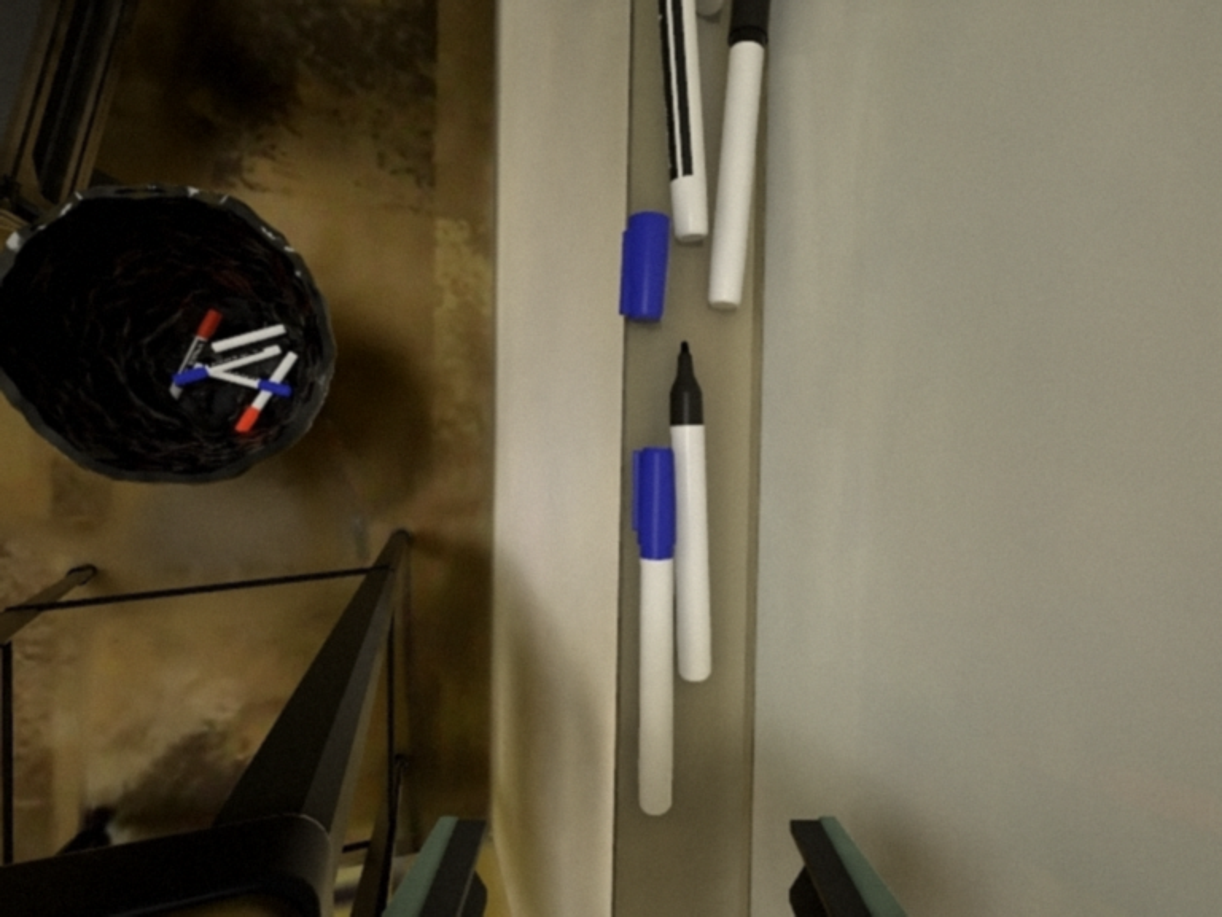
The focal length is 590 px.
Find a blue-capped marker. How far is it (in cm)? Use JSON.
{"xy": [659, 519], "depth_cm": 21.3}
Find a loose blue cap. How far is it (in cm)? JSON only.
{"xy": [648, 255], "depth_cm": 20.5}
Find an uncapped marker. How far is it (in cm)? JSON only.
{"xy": [696, 529], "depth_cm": 21.8}
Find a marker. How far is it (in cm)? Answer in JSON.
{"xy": [688, 153], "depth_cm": 21.1}
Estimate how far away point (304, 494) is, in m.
0.914
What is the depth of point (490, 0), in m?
0.983
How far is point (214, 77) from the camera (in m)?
0.854
